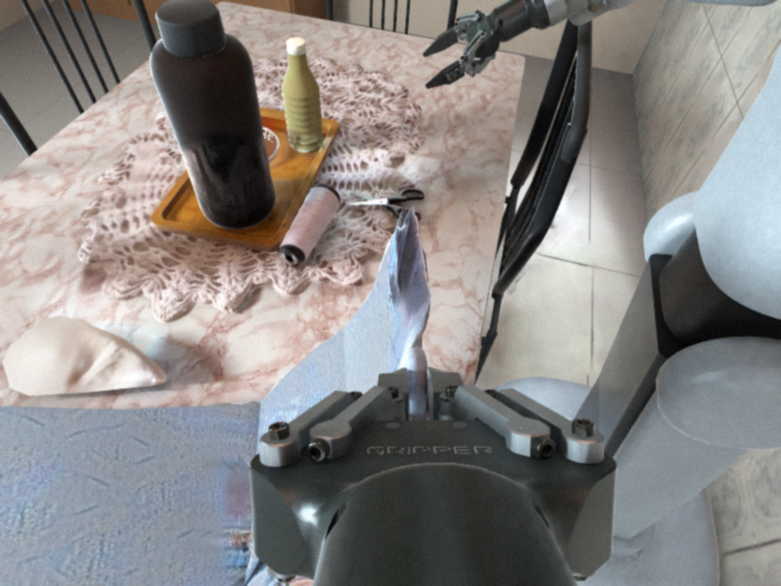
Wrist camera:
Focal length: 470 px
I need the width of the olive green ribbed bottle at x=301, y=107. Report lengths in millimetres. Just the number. 60
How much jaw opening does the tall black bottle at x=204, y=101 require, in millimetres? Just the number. 108
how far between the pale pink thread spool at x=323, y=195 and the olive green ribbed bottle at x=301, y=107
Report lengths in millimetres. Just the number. 165
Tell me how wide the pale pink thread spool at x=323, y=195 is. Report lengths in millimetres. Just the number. 46
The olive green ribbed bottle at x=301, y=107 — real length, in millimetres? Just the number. 159
